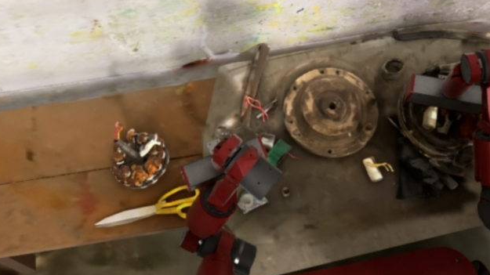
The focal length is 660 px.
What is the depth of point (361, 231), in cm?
147.7
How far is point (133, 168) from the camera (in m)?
1.528
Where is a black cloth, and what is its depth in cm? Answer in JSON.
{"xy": [423, 180], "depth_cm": 149.7}
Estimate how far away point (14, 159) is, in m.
1.594
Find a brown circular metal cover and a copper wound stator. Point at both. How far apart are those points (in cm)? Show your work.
Brown circular metal cover: at (322, 123), depth ≈ 153.2 cm
Copper wound stator: at (138, 167), depth ≈ 152.4 cm
Difference across the image ≈ 43.6 cm
Depth difference = 153.2 - 152.4 = 0.8 cm
Total distance = √(difference across the image² + depth difference²) = √(43.6² + 0.8²) = 43.6 cm
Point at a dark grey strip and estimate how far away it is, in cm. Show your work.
Pixel: (409, 36)
Opposite edges: (392, 34), (485, 38)
Size in pixels = √((485 - 392)² + (38 - 34)²) = 93 px
Real size ≈ 22.4 cm
Distance from the camera = focal length × real size / size in pixels = 660 × 22.4 / 93 = 159.0 cm
